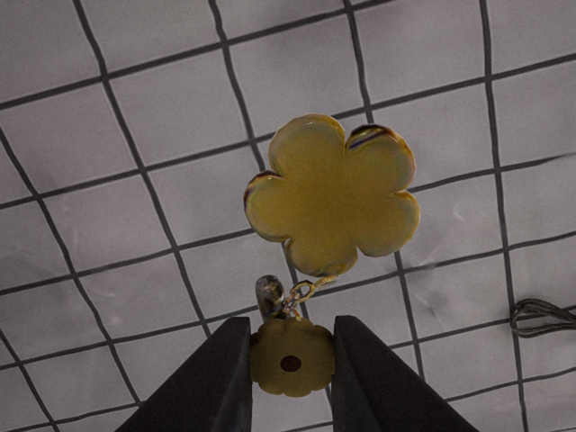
The dark cord necklace at (572, 327) has a depth from the camera of 24.6 cm.
Along the camera's viewing axis, the surface at (319, 146) is 6.2 cm out.
The surface at (516, 346) and the dark cord necklace at (572, 327) are 2.7 cm apart.
The depth of the surface at (159, 16) is 19.3 cm.
Along the camera's viewing axis, the surface at (98, 123) is 20.6 cm out.
The nearer to the camera, of the surface at (471, 335) and the surface at (86, 31), is the surface at (86, 31).
In camera coordinates, the surface at (89, 323) has a depth of 24.8 cm.
As the crow flies, the surface at (98, 123) to the surface at (319, 146) is 16.5 cm.
